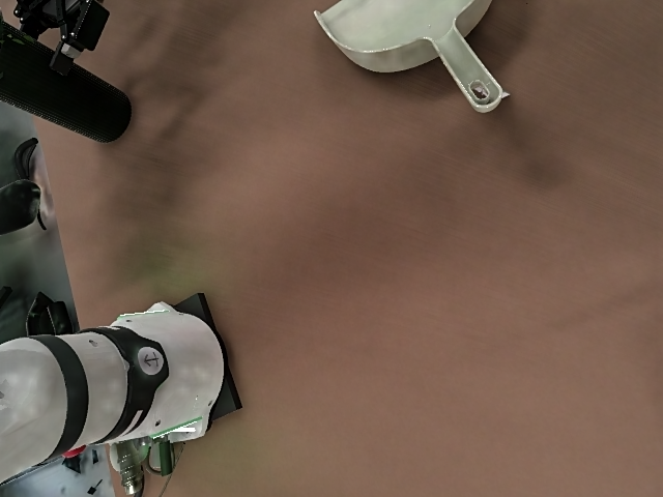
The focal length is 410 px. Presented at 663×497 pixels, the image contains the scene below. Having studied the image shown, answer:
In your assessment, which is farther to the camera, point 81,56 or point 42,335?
point 81,56

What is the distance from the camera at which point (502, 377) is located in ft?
1.425

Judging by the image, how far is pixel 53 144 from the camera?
737 mm

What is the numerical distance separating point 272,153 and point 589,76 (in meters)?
0.389

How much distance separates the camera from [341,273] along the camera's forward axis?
1.683 ft

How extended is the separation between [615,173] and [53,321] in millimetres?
1874

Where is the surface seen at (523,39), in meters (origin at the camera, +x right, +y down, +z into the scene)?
(0.223, -0.242, 0.473)

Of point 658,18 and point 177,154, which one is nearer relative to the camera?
point 658,18

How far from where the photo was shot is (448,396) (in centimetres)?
45.1

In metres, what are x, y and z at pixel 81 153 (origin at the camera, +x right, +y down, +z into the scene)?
(-0.434, -0.165, 0.708)

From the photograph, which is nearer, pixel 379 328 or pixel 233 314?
pixel 379 328

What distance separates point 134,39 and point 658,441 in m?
0.898

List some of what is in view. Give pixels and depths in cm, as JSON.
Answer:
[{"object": "dustpan", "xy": [422, 32], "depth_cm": 51.5}]

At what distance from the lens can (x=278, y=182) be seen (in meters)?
0.563

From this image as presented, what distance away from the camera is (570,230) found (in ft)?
1.412

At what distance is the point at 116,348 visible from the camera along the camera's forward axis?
417 mm

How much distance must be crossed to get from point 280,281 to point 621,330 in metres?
0.382

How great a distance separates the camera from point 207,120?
62.0cm
